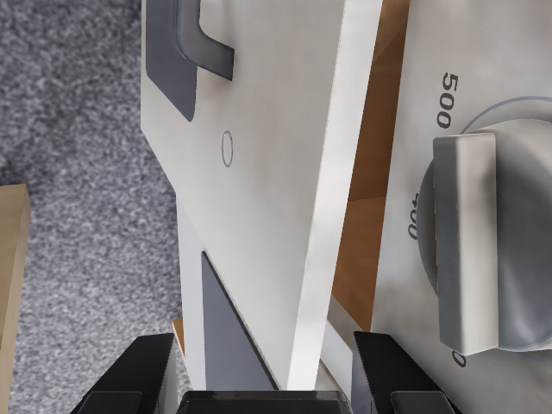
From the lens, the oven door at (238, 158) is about 18.8 centimetres away.
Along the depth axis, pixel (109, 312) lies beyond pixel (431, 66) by 49.1 centimetres.
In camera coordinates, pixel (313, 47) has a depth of 12.8 centimetres.
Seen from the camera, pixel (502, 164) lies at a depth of 8.8 centimetres.
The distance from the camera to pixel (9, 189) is 50.0 centimetres.
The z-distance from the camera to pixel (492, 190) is 9.0 centimetres.
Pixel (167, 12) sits 29.8 centimetres from the camera.
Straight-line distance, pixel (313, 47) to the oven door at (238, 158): 6.9 centimetres.
